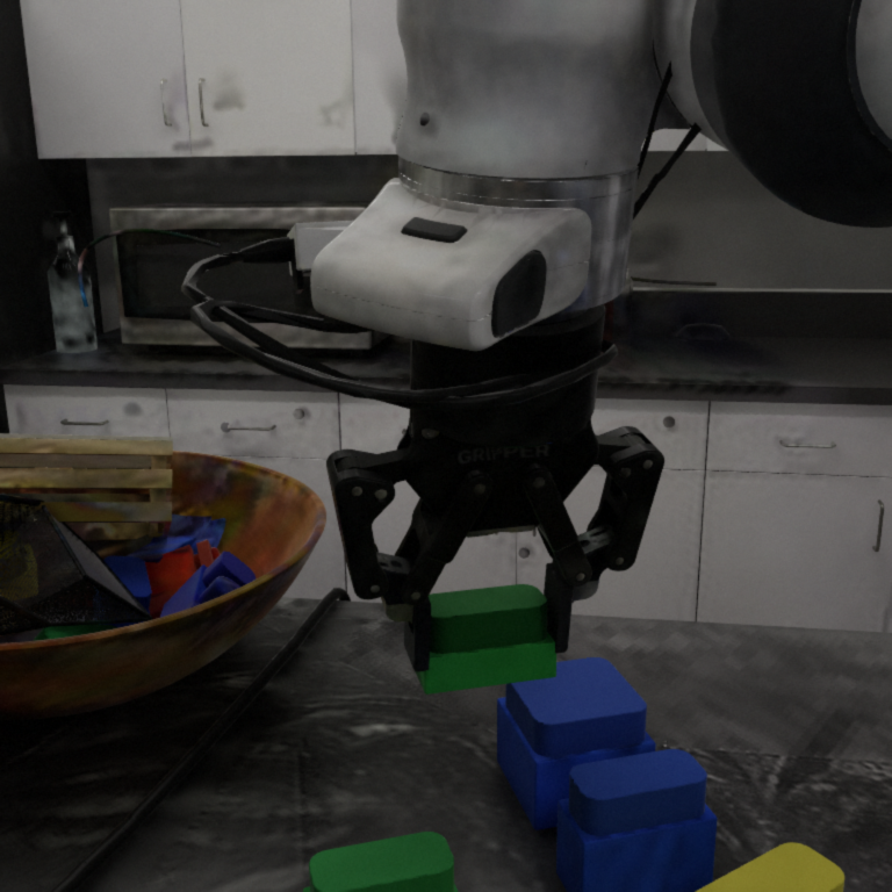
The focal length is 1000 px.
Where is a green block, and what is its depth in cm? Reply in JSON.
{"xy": [480, 627], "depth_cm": 44.9}
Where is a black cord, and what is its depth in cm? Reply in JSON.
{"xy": [77, 873], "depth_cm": 44.1}
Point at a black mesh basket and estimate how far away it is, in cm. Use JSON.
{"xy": [120, 594], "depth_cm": 59.1}
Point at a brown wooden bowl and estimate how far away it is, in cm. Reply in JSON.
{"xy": [152, 659], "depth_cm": 53.0}
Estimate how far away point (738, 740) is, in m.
0.561
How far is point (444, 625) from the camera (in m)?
0.445
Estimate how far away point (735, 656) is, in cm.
65.7
